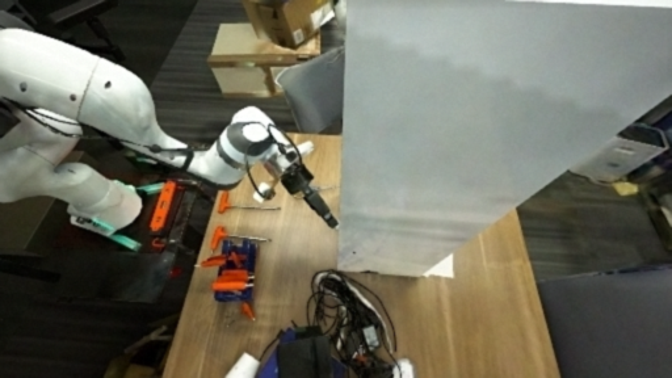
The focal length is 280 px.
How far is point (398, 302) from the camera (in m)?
0.946
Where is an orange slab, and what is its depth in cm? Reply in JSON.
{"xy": [166, 206], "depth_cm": 98.5}
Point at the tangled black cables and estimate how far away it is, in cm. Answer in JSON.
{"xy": [356, 351], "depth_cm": 83.4}
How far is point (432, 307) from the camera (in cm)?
93.8
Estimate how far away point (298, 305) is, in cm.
94.2
